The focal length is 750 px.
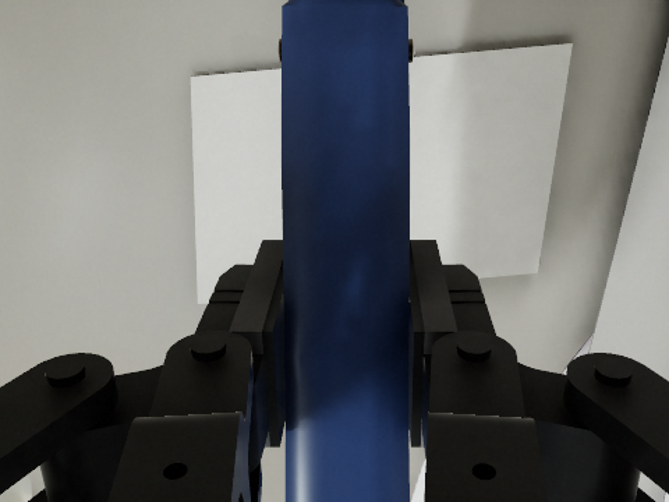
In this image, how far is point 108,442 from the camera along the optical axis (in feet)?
0.334

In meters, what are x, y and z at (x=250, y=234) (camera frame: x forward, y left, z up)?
(0.221, 0.025, 0.005)

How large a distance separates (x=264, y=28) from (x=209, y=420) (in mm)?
137

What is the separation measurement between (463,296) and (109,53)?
126mm

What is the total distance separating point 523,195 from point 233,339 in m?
0.126

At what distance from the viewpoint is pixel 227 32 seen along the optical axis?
199mm

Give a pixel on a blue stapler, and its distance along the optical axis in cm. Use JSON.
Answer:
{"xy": [332, 340], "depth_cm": 12.3}

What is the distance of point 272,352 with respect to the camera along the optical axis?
0.115 m

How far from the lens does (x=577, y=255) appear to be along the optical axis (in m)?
0.221

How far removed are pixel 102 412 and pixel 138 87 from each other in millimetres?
126

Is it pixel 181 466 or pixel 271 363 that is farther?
pixel 271 363

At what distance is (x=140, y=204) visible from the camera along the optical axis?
0.221 meters

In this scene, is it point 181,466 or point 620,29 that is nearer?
point 181,466

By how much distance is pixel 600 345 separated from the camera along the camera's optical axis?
0.730 ft

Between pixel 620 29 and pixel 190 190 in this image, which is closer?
pixel 620 29

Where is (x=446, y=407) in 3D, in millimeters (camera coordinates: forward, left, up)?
(94, -14, -20)

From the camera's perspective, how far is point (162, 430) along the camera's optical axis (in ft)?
0.275

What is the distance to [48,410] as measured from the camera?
0.315 feet
